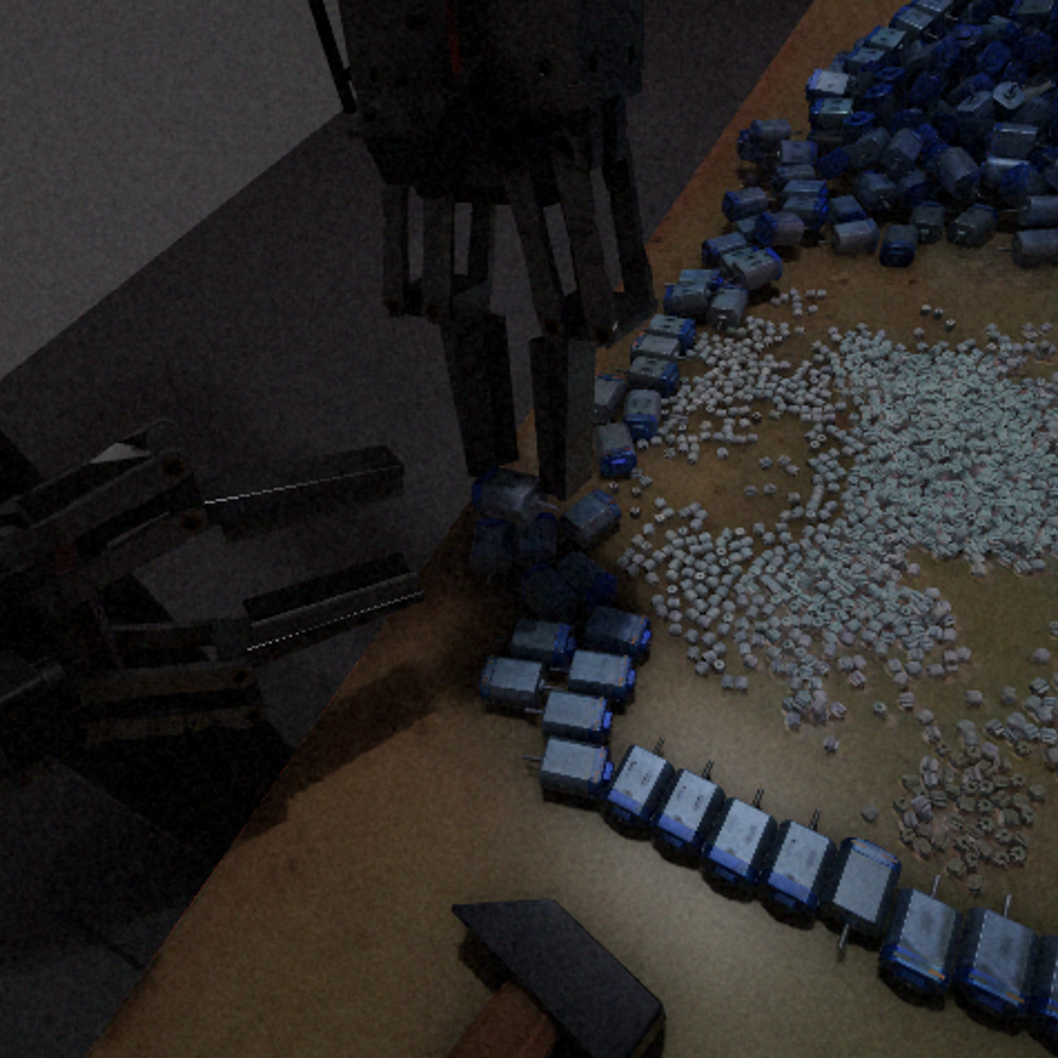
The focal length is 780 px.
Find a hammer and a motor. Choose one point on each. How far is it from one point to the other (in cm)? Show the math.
Hammer: at (564, 952), depth: about 24.2 cm
Motor: at (502, 488), depth: about 29.6 cm
Difference across the image: about 14.9 cm
Depth difference = 29.6 - 24.2 = 5.4 cm
Distance = sqrt(difference across the image^2 + depth difference^2) = sqrt(14.9^2 + 5.4^2) = 15.8 cm
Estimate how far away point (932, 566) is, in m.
0.338
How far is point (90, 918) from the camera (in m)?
1.007
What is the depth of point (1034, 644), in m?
0.308
